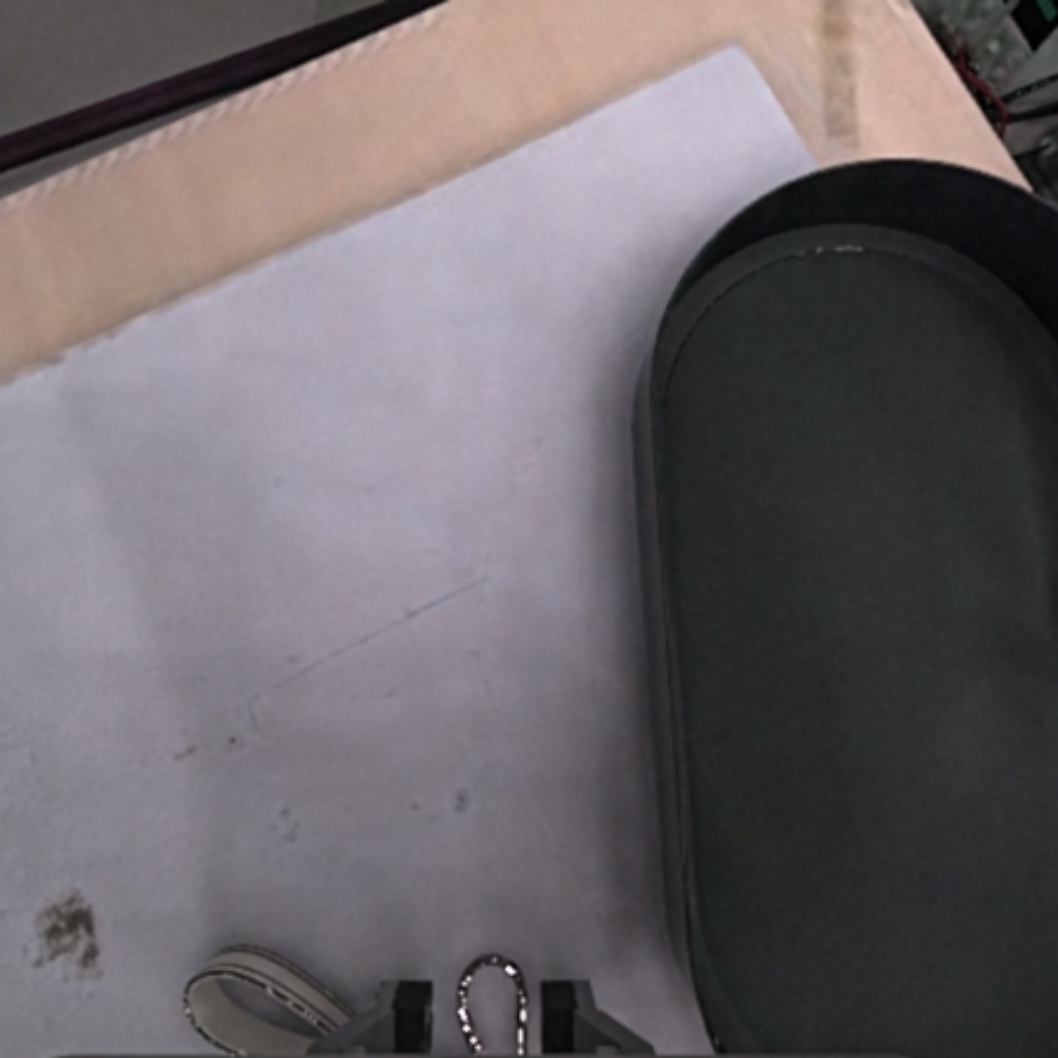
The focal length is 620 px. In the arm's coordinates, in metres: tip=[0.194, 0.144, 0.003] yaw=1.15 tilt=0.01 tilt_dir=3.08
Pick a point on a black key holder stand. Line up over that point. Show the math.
Black key holder stand: at (792, 416)
Going straight down, the gripper lands at: (487, 986)
Gap right in the picture ≈ 0.102 m
Gap up in the picture ≈ 0.179 m
Picture right, in the arm's axes = (cos(yaw), sin(yaw)) = (cos(1.15), sin(1.15)) = (0.408, 0.913)
Picture up, in the arm's axes = (-sin(yaw), cos(yaw)) = (-0.913, 0.408)
Move = gap right × picture right + gap up × picture up = 0.102 × (0.408, 0.913) + 0.179 × (-0.913, 0.408) = (-0.122, 0.166) m
New position = tip + move = (0.194, 0.144) + (-0.122, 0.166) = (0.072, 0.310) m
Distance to move = √((-0.122)² + 0.166²) = 0.206 m
Already lined up (within 0.02 m)? 0.206 ≥ 0.02, so no
